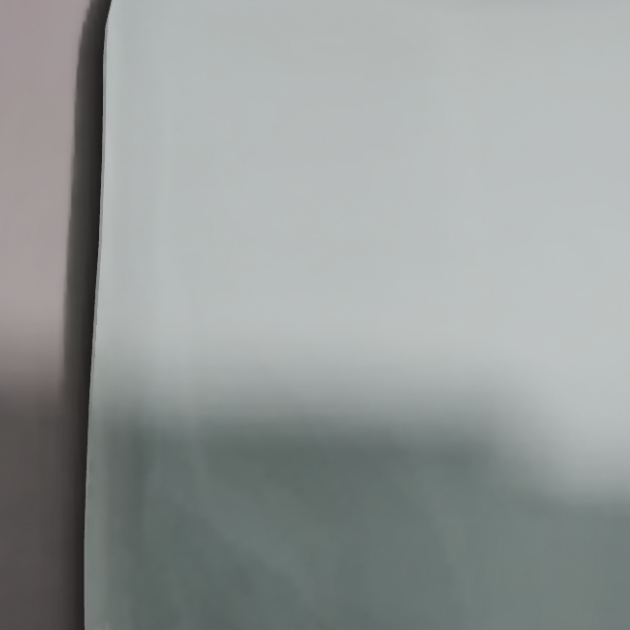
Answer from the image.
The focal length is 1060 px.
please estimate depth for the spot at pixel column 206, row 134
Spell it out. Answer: Ninety-eight millimetres.
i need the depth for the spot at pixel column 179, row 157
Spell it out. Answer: Ninety-seven millimetres.
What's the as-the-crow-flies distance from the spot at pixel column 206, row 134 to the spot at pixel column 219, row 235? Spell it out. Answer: Nine millimetres.
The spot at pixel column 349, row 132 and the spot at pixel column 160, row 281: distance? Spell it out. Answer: Twenty-three millimetres.
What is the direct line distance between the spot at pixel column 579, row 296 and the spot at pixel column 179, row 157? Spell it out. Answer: Forty millimetres.
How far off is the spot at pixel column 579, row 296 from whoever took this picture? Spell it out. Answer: One hundred two millimetres.
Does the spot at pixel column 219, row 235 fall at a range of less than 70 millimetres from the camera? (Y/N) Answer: N.
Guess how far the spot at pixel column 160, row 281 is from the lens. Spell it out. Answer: Ninety-seven millimetres.
